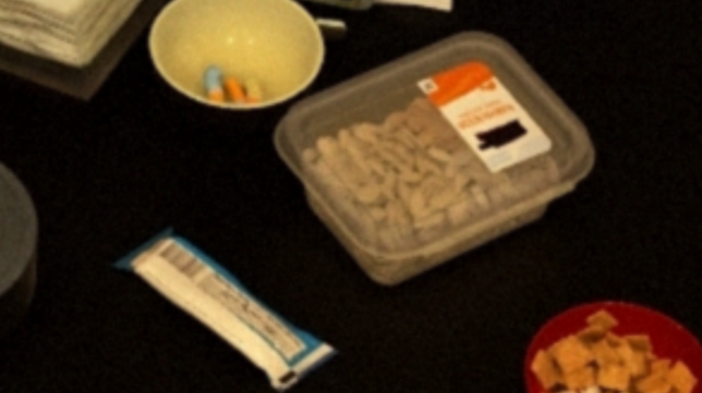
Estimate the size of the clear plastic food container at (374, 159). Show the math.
Real span ≈ 18.3 cm
Opposite edges: (313, 208), (556, 95)
Span in pixels = sqrt((556 - 313)^2 + (208 - 95)^2) = 268 px
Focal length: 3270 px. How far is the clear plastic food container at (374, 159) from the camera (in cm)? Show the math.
Depth = focal length * real span / span in pixels = 3270 * 18.3 / 268 = 223.3 cm
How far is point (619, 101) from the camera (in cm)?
225.4
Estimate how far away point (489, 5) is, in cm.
230.2
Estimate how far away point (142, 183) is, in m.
2.15
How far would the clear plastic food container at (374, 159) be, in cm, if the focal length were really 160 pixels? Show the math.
Depth = focal length * real span / span in pixels = 160 * 18.3 / 268 = 10.9 cm
